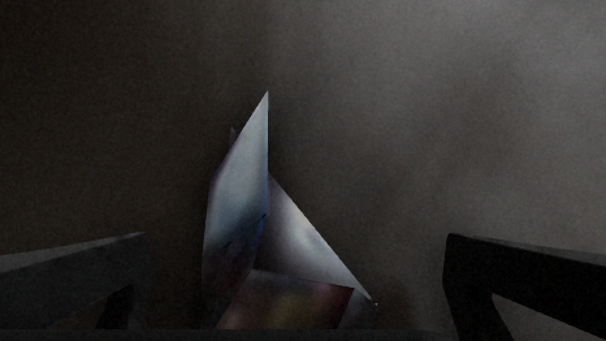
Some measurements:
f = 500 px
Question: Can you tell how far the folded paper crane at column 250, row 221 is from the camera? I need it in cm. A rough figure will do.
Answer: roughly 13cm

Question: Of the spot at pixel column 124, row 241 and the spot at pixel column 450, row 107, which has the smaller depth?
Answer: the spot at pixel column 124, row 241

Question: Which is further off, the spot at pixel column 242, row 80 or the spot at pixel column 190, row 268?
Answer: the spot at pixel column 242, row 80

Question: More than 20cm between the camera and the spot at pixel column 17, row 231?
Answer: no

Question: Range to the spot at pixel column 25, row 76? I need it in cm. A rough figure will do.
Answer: roughly 16cm

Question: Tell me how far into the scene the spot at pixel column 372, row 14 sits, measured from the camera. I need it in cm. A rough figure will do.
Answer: roughly 18cm

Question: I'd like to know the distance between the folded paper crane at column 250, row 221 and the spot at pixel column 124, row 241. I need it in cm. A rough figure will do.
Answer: roughly 4cm

